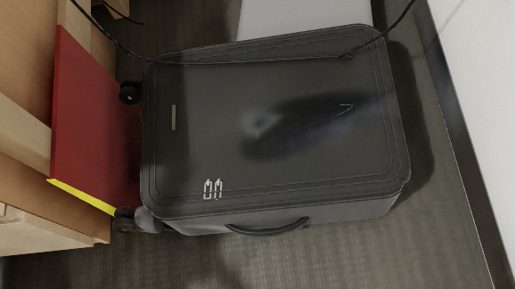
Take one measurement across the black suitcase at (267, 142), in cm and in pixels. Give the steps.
Actual size: about 50.1 cm
Edge pixels: (140, 156), (403, 128)
Size in pixels = sqrt((403 - 140)^2 + (156 - 128)^2) = 264 px
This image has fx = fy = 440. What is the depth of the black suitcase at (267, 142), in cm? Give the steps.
Depth = focal length * actual size / size in pixels = 440 * 50.1 / 264 = 83.5 cm
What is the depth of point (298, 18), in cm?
101.5
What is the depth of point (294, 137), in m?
0.833
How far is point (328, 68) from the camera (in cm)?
87.0
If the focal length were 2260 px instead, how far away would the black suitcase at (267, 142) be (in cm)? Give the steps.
Depth = focal length * actual size / size in pixels = 2260 * 50.1 / 264 = 428.9 cm
